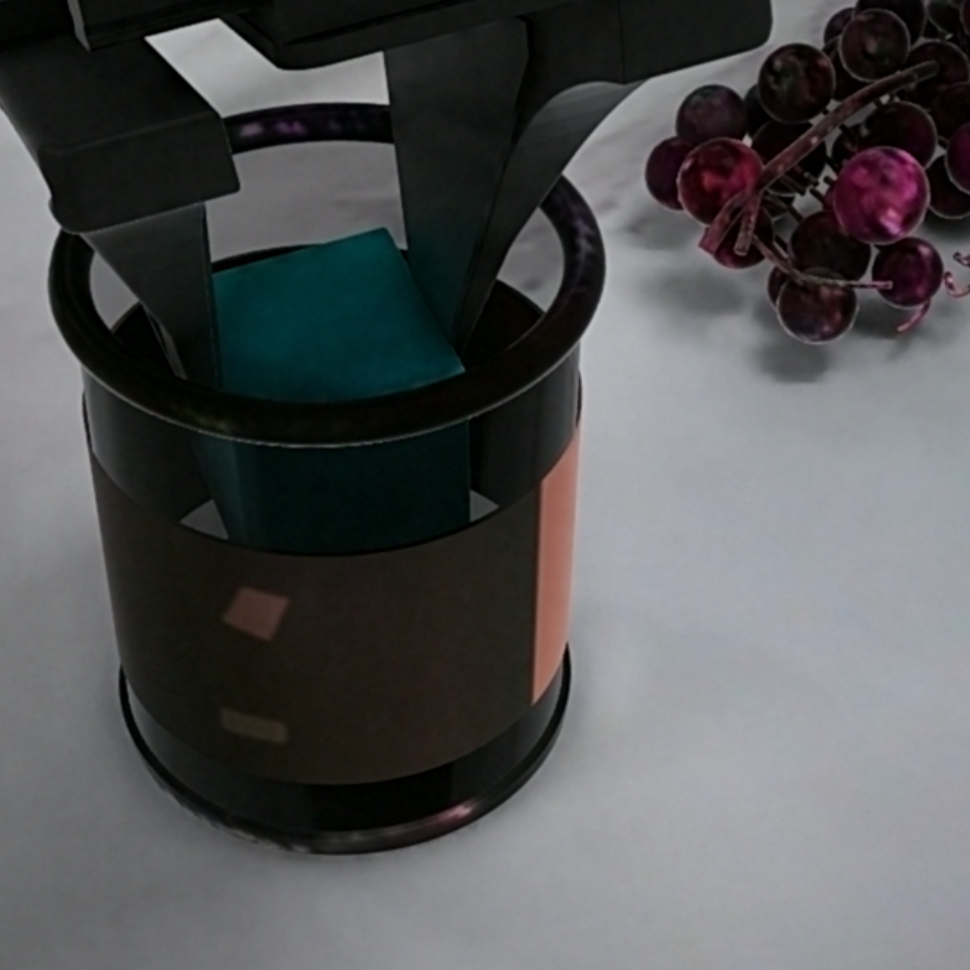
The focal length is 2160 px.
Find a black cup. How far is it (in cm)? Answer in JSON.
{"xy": [246, 563], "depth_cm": 33.6}
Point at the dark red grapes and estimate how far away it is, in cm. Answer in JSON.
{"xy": [822, 283], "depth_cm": 46.1}
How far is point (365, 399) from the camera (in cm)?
31.5
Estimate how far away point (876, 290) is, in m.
0.481
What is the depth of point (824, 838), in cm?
37.8
